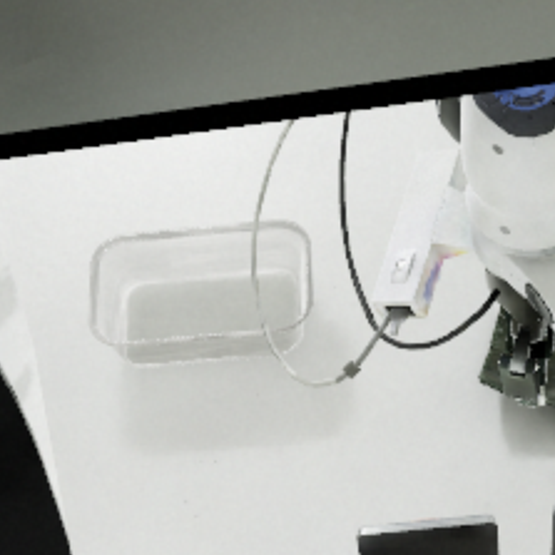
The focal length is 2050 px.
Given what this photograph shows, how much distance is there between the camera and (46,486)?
3.889 ft

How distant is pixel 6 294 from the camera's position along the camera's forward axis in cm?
116.6

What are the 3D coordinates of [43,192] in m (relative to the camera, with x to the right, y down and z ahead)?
(-0.199, -0.072, 1.771)

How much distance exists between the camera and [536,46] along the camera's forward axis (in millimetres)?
916

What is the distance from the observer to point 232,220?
5.667 feet

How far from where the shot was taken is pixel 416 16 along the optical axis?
93.5cm

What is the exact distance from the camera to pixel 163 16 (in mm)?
955

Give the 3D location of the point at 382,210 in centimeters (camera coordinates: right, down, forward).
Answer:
(8.7, -5.6, 171.2)

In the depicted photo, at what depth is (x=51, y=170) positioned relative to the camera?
178.4cm

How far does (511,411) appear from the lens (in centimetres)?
158.6

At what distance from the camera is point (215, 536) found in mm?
1561

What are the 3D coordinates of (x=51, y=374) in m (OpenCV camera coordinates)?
(-0.183, 0.079, 1.665)
